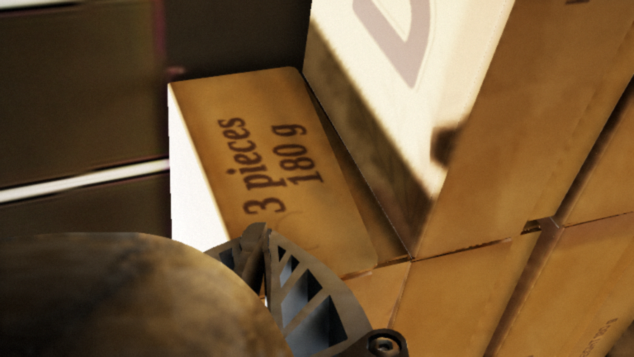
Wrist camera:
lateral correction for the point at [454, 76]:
right
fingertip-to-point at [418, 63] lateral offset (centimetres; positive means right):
3.9
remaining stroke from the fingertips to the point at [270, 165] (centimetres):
4.6
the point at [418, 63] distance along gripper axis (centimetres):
2.0
